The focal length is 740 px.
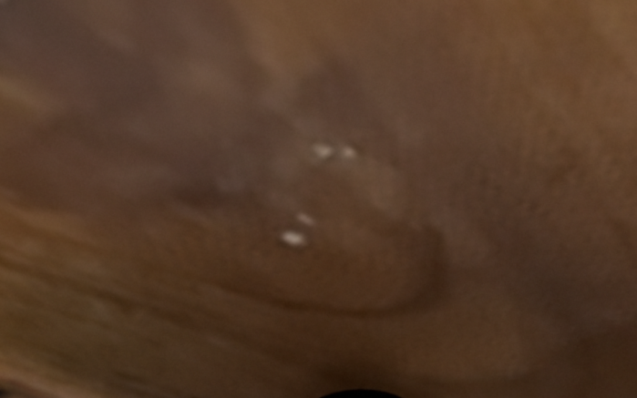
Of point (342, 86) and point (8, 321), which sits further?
point (8, 321)

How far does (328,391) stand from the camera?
0.403 feet

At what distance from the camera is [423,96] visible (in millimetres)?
86

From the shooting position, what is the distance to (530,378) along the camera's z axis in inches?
4.80

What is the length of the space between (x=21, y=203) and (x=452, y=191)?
0.181 ft

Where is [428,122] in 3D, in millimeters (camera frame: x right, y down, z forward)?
(13, -9, 89)

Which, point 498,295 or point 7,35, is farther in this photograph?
point 498,295

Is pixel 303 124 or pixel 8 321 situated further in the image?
pixel 8 321

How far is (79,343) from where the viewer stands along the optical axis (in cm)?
11.3

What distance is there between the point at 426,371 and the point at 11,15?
8.0 cm

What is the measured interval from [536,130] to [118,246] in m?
0.056

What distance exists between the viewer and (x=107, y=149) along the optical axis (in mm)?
91

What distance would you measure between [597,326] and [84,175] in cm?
7.9

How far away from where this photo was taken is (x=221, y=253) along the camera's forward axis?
102 millimetres

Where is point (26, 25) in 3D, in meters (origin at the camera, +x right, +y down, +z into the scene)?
(-0.031, -0.018, 0.080)

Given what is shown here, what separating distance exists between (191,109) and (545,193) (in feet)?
0.152

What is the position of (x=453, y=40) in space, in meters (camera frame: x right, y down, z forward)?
(0.015, -0.017, 0.082)

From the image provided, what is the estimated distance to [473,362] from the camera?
0.390 ft

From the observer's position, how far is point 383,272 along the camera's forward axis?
10.5 cm

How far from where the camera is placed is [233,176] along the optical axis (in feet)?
0.307

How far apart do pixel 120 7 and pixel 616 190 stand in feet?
0.213
